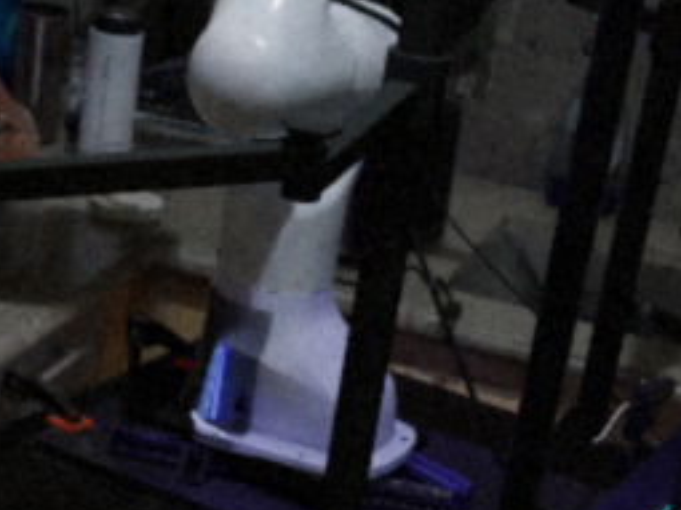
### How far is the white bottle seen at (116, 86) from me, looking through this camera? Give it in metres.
2.38 m.

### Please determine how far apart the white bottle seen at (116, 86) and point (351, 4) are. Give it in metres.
0.86 m.

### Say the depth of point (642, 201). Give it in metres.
1.80 m.

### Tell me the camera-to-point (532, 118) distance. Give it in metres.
2.65 m.

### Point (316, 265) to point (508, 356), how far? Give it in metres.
0.54 m.

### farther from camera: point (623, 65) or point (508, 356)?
Point (508, 356).

